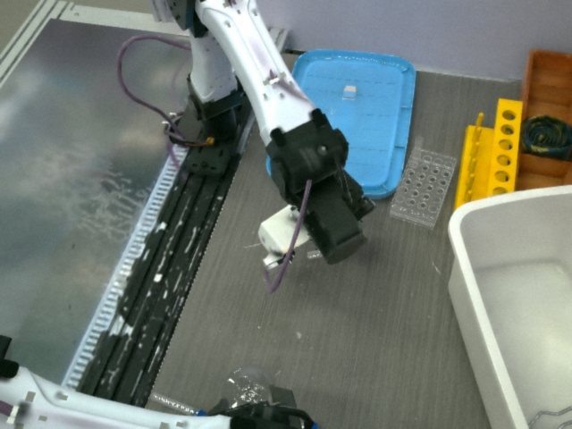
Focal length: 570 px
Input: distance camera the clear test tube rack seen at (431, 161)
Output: 0.979 m
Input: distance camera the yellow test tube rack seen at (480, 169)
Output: 0.986 m
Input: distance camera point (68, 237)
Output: 0.995 m
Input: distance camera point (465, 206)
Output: 0.755 m
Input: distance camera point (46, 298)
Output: 0.935 m
